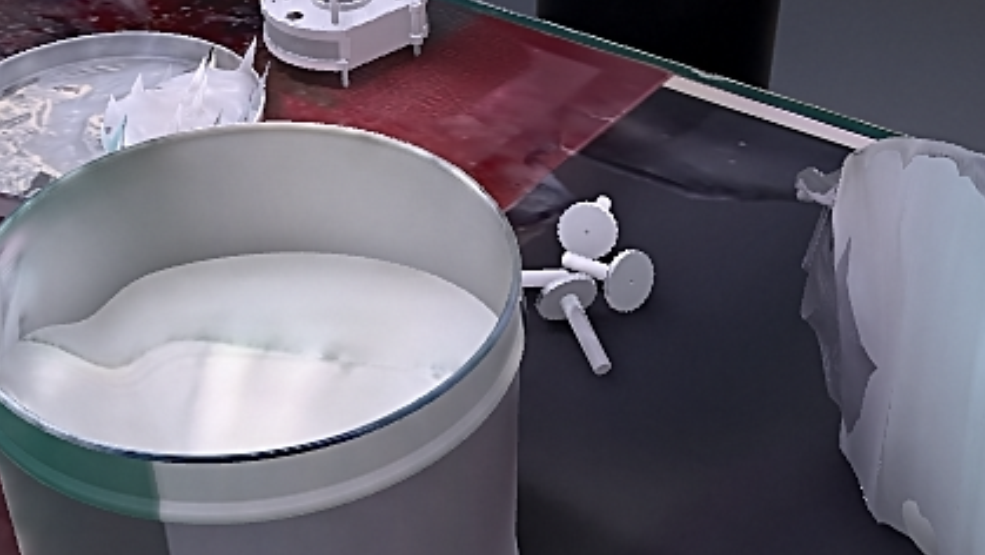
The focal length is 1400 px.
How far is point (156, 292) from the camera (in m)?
0.382
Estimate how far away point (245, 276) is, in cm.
38.7
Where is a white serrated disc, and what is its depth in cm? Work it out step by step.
Pixel: (577, 231)
Edge pixels: (559, 237), (615, 223)
Apparent span = sqrt((615 - 559)**2 + (237 - 223)**2) = 58 px
Physical span ~ 2.0 cm
Distance = focal length * physical span / apparent span = 1400 * 2.0 / 58 = 48.3 cm
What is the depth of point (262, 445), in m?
0.335
